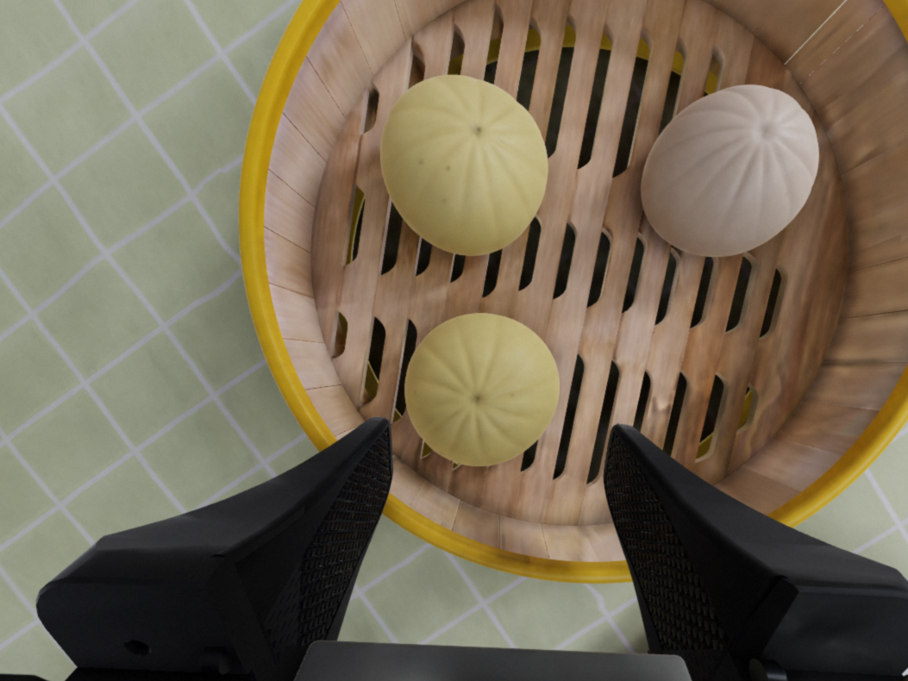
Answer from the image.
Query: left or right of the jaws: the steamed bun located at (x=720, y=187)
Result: right
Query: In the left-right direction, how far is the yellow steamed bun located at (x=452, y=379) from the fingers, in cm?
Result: 1.6 cm to the left
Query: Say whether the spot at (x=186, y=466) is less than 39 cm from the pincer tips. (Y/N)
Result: Y
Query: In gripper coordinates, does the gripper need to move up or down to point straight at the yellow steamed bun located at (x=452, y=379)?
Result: up
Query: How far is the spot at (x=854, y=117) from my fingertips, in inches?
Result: 6.6 in
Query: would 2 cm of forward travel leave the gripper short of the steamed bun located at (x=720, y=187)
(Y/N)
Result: Y
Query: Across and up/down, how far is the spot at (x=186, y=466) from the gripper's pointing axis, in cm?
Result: 15.2 cm to the left / 4.7 cm down
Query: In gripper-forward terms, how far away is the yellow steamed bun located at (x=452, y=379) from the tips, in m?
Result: 0.009 m
